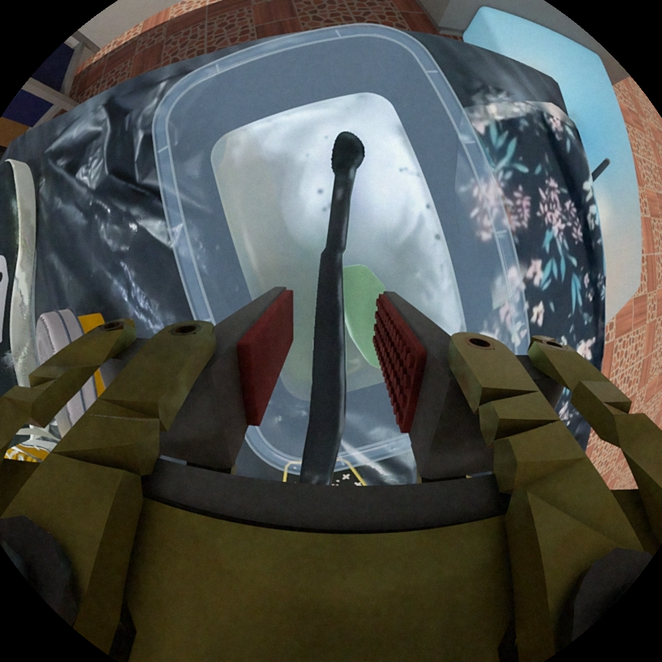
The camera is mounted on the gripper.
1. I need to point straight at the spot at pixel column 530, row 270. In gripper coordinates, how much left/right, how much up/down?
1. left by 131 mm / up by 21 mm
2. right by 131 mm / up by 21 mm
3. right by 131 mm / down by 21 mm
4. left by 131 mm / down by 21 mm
2
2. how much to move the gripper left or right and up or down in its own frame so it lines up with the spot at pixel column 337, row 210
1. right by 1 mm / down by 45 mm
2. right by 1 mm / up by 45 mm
2
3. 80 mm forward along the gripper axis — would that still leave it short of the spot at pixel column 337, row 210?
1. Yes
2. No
2
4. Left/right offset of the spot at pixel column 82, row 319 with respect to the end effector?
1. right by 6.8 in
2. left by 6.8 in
2
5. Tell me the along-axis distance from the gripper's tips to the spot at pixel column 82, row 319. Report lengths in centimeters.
2.1 cm
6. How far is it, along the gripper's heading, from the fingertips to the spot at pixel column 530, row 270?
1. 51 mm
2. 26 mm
1
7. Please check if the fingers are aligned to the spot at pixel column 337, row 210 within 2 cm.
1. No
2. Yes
1
